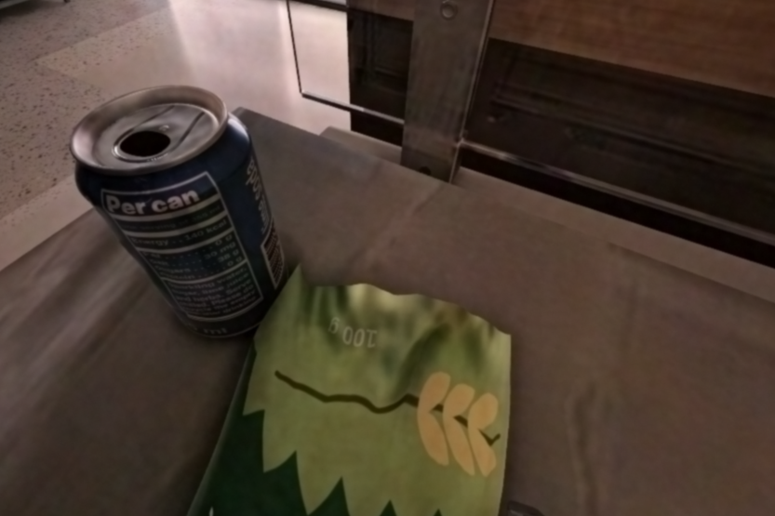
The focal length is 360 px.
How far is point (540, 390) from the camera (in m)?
0.185
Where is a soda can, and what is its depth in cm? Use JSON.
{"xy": [200, 188], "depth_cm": 12.9}
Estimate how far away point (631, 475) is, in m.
0.162
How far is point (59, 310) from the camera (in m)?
0.214
